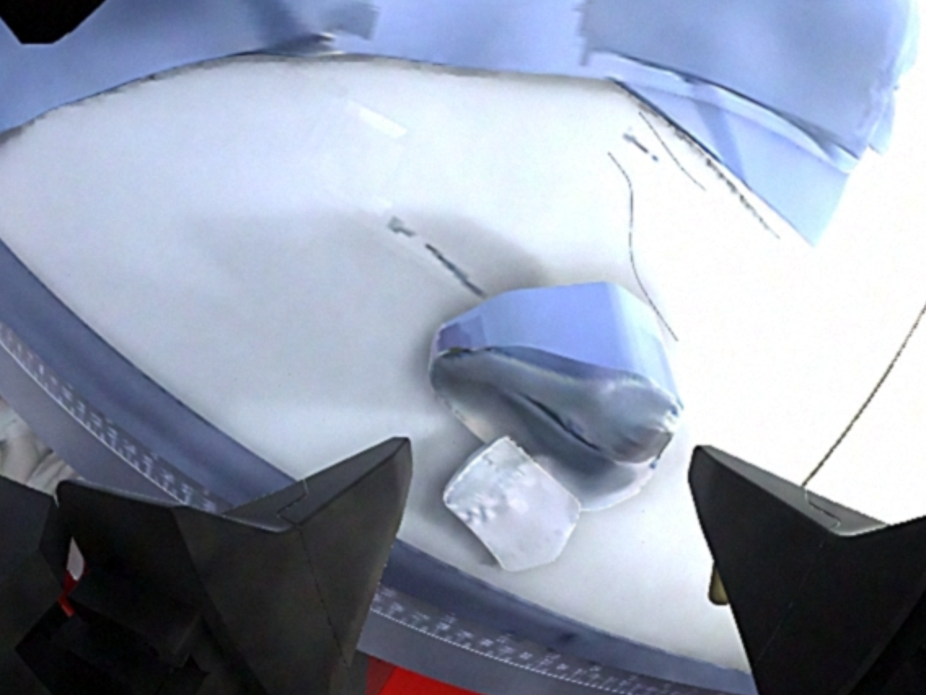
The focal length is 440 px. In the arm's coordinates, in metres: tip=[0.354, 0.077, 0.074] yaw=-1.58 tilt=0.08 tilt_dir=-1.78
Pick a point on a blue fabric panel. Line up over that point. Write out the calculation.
Blue fabric panel: at (786, 185)
Going straight down, the gripper lands at: (549, 443)
Error right in the image ~ 0.066 m
Error up in the image ~ 0.076 m
Image right, in the arm's axes = (cos(yaw), sin(yaw)) = (cos(-1.58), sin(-1.58)) = (-0.009, -1.000)
Image up, in the arm's axes = (-sin(yaw), cos(yaw)) = (1.000, -0.009)
Move = error right * image right + error up * image up = 0.066 * (-0.009, -1.000) + 0.076 * (1.000, -0.009) = (0.075, -0.067) m
Goal = tip + move = (0.354, 0.077) + (0.075, -0.067) = (0.429, 0.010) m
Distance to move = sqrt(0.075**2 + (-0.067)**2) = 0.101 m
Lined up before moving (within 0.02 m)? 0.101 >= 0.02, so no
